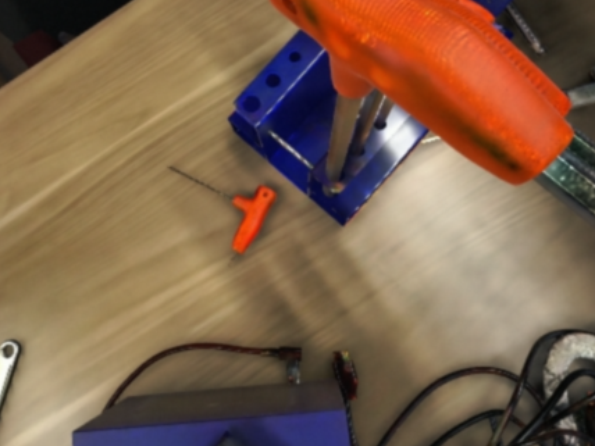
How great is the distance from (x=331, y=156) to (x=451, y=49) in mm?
127

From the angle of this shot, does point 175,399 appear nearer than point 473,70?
No

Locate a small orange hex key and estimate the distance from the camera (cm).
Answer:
(257, 209), 33.7 cm

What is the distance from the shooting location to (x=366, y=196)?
316mm

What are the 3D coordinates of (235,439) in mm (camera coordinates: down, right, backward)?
(130, -38, -246)

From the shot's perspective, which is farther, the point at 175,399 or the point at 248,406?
the point at 175,399

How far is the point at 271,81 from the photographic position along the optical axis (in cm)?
33.1

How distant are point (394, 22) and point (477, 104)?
2.9cm

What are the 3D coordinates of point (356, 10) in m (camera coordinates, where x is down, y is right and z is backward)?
(-0.055, 0.015, -0.110)

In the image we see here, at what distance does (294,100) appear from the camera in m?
0.298

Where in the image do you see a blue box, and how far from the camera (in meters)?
[235, 403], 0.283 meters

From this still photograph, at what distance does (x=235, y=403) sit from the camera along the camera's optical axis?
0.927ft

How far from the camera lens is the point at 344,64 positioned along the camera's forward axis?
124 millimetres

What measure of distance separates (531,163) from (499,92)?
19 mm

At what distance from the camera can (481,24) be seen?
0.432 feet

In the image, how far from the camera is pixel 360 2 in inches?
4.33

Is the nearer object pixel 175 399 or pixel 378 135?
pixel 378 135

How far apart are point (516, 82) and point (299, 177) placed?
0.254m

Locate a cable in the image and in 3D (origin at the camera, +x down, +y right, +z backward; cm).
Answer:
(292, 363), at (10.9, -0.5, -32.5)

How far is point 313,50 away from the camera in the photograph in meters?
0.282
